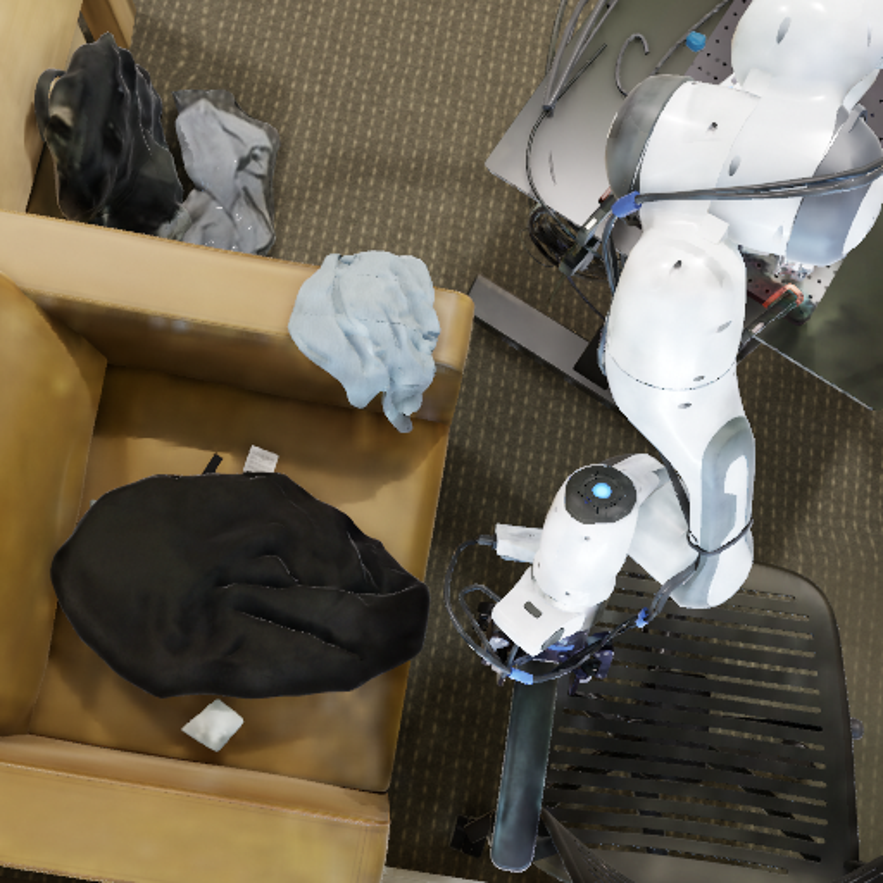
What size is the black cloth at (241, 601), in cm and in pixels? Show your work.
True size ~ 42.4 cm
Edge pixels: (110, 491), (347, 691)
Size in the image = sqrt((347 - 110)**2 + (691 - 491)**2) = 310 px
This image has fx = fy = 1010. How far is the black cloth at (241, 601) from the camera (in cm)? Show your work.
Depth = focal length * true size / size in the image = 1010 * 42.4 / 310 = 138.1 cm
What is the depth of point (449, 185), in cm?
212.0
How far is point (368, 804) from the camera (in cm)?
129.9
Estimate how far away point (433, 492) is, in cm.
154.8
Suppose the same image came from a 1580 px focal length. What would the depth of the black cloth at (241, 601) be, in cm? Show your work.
Depth = focal length * true size / size in the image = 1580 * 42.4 / 310 = 216.1 cm
